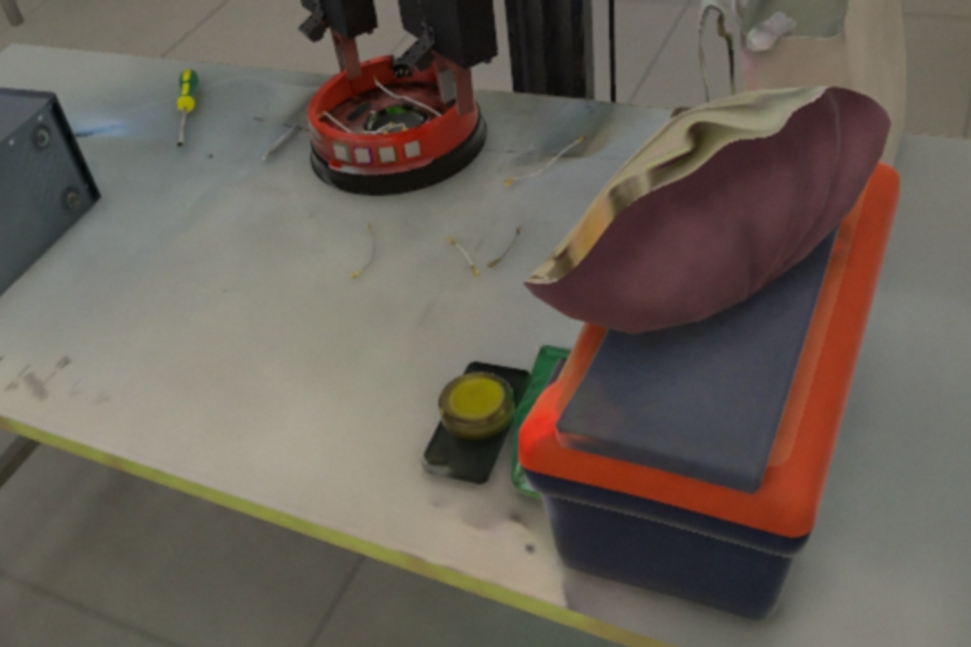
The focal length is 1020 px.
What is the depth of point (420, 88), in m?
1.391
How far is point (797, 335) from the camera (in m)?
0.730
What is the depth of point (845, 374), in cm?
72.7
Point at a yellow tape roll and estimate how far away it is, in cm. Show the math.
Pixel: (468, 405)
Opposite edges: (439, 412), (514, 399)
Apparent size = √((514 - 439)² + (412 - 399)²) = 76 px
Actual size ≈ 7.0 cm
Depth = focal length · actual size / apparent size = 1020 · 7.0 / 76 = 93.9 cm
